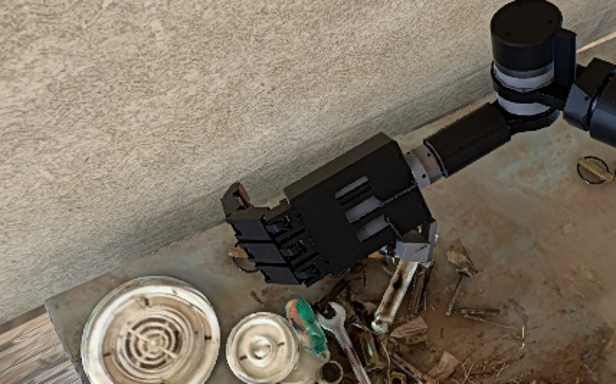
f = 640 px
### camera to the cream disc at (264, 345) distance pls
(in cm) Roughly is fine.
81 centimeters.

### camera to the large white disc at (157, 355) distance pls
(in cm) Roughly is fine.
80 centimeters.

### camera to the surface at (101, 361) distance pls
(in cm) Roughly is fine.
80 centimeters.

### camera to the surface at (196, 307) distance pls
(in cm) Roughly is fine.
82 centimeters.

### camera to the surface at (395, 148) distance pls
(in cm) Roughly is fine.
67 centimeters.

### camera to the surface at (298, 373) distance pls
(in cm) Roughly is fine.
81 centimeters.

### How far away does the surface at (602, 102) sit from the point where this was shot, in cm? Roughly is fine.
59 centimeters.

